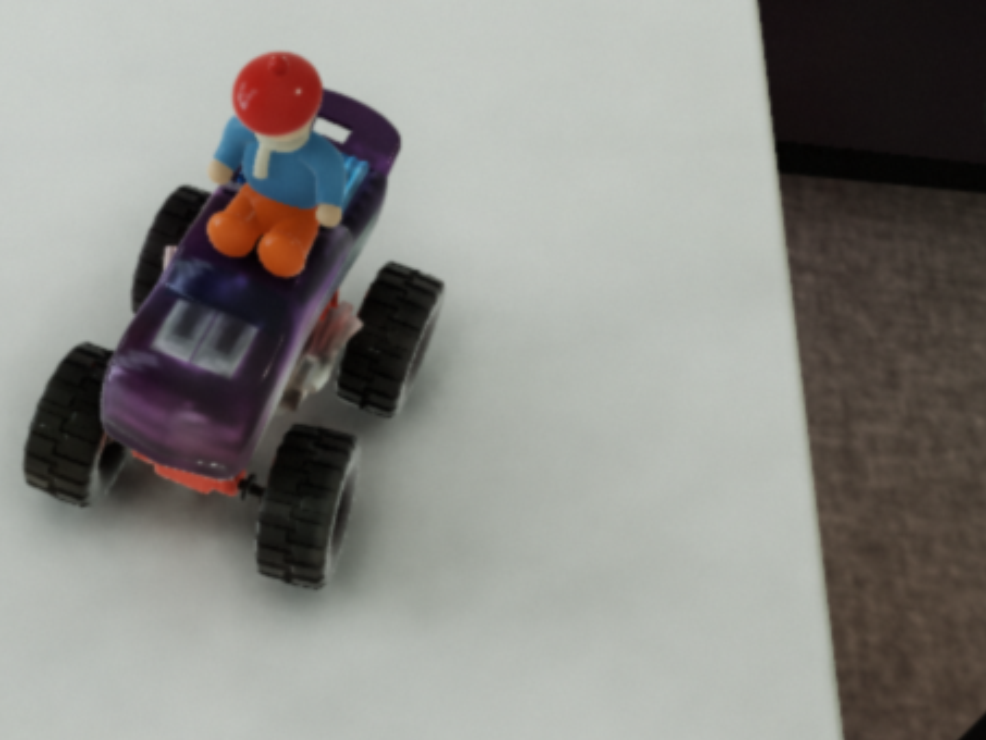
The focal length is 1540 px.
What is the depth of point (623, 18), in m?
0.355
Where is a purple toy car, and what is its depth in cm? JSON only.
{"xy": [186, 362], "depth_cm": 23.7}
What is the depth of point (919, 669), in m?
1.144
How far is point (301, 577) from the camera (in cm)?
25.5
